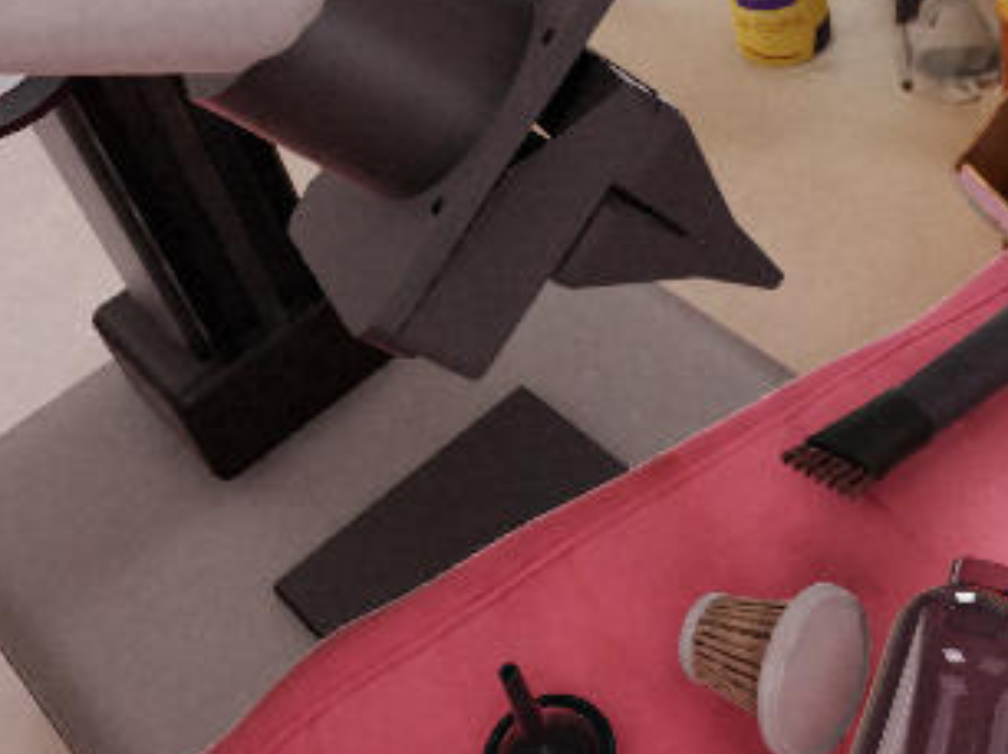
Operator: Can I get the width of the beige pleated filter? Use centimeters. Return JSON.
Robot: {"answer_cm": 5.2}
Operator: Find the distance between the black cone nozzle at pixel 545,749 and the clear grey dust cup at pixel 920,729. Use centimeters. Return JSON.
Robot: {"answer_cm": 11.5}
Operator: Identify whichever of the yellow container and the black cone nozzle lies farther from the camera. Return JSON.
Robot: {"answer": "yellow container"}
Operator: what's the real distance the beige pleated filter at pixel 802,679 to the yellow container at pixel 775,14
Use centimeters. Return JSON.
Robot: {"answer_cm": 107.8}
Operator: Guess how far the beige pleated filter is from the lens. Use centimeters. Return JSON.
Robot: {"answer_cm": 42.5}
